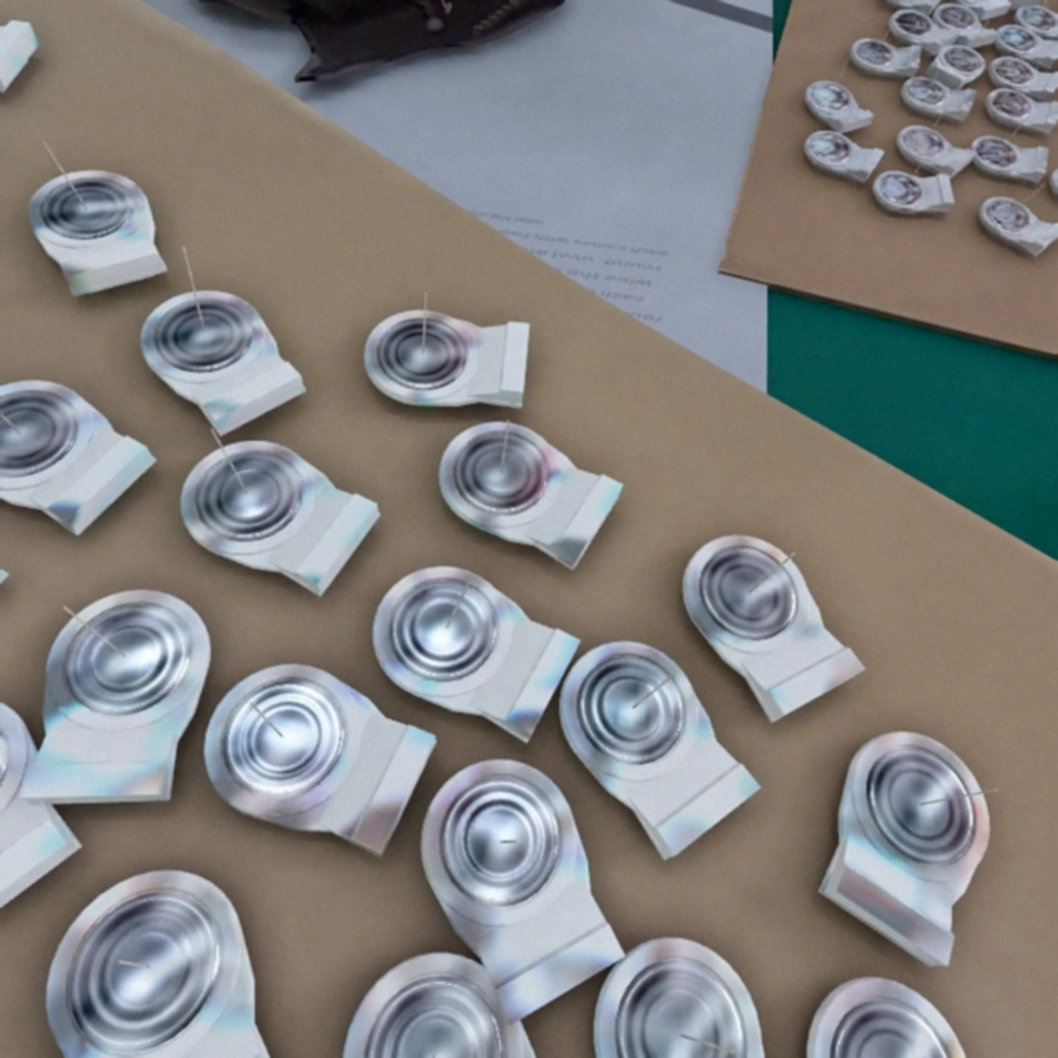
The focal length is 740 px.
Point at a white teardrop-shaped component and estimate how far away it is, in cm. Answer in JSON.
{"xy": [779, 631], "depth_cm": 11.7}
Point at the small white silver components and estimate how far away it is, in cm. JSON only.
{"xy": [491, 893], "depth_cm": 9.5}
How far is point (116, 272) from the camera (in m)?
0.132
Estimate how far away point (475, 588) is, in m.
0.115
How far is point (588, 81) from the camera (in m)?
0.319
